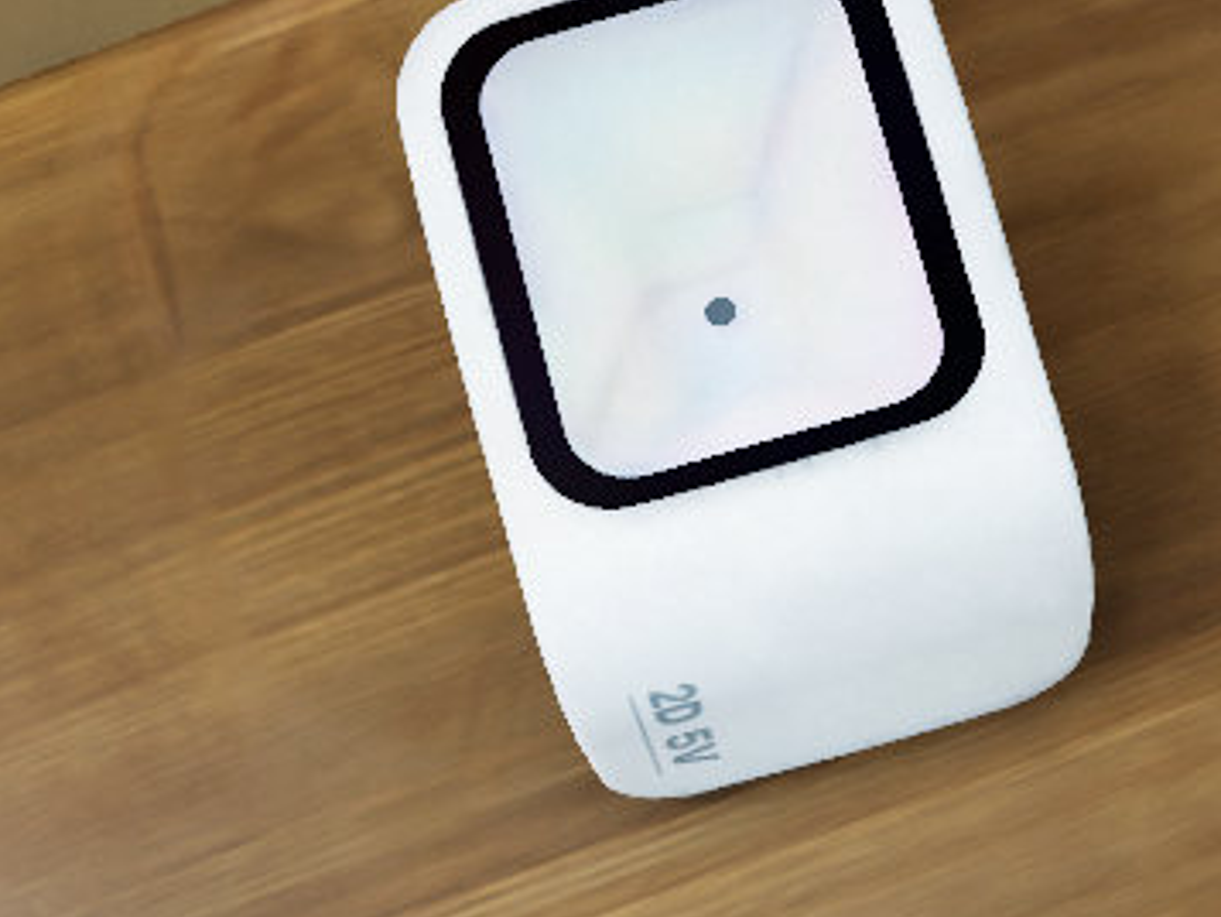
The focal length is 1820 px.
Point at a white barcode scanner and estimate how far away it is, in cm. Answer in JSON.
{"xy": [843, 422], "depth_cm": 28.1}
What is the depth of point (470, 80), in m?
0.291
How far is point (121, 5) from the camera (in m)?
0.425
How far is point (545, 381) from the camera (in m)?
0.285
